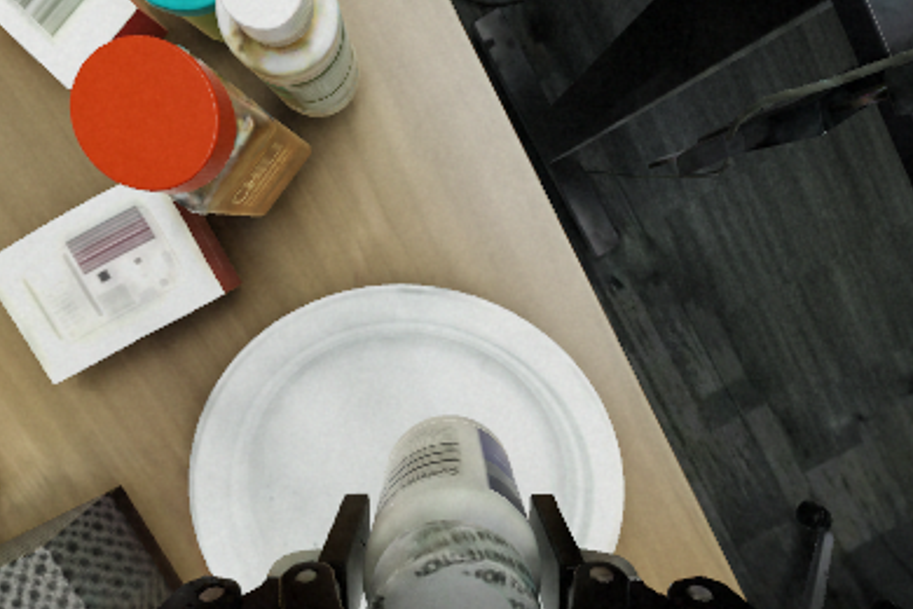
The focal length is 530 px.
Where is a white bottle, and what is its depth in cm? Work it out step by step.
Position in the image: (434, 471)
Edge pixels: (377, 509), (522, 501)
Apparent span = √((522 − 377)² + (509 − 501)²) = 145 px
Real span ≈ 3.9 cm
Depth = focal length × real span ÷ apparent span = 530 × 3.9 ÷ 145 = 14.3 cm
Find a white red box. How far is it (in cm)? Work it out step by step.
Position in the image: (43, 282)
Edge pixels: (16, 325), (205, 219)
Apparent span = √((205 − 16)² + (325 − 219)²) = 217 px
Real span ≈ 9.7 cm
Depth = focal length × real span ÷ apparent span = 530 × 9.7 ÷ 217 = 23.7 cm
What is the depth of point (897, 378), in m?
1.392
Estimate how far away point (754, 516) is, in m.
1.449
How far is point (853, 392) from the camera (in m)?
1.397
